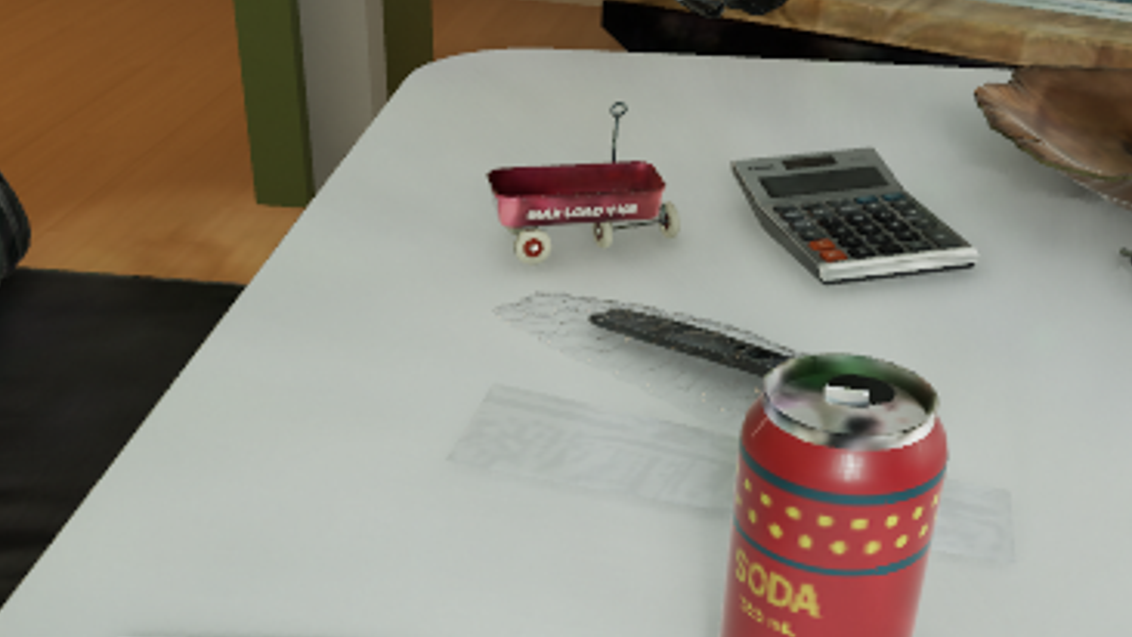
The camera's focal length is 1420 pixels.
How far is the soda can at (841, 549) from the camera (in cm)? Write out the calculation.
True span ≈ 6.3 cm
Edges: (730, 528), (927, 565)
Apparent span = √((927 − 730)² + (565 − 528)²) = 200 px
Distance from the camera = focal length × true span ÷ apparent span = 1420 × 6.3 ÷ 200 = 44.7 cm
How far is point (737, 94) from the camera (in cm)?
109.8
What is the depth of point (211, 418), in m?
0.673
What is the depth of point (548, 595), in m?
0.558
